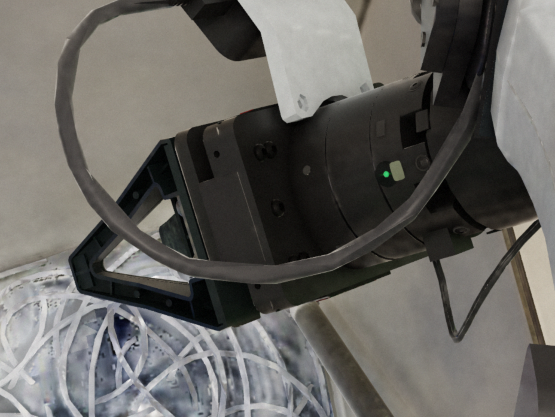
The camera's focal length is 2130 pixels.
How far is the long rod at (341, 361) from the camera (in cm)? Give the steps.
Real size ≈ 1.7 cm
Endpoints: (327, 371), (352, 354)
Size in the image = √((352 − 327)² + (371 − 354)²) = 30 px
Depth = focal length × real size / size in the image = 2130 × 1.7 / 30 = 120.7 cm
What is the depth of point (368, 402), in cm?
110.8
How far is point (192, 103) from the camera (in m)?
1.132
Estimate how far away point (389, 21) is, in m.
1.037
